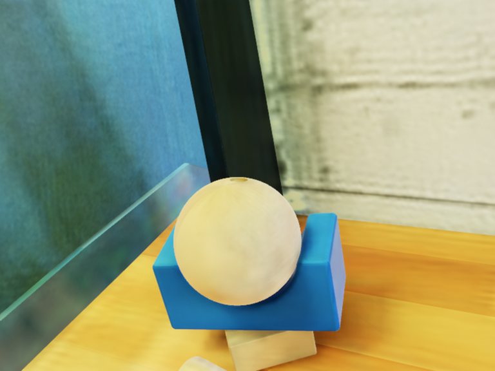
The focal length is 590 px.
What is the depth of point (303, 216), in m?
0.290
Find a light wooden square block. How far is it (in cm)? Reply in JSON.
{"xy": [262, 353], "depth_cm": 20.4}
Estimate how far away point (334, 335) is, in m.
0.216
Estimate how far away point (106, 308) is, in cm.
25.5
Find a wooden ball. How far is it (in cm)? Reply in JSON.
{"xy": [240, 228], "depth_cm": 17.3}
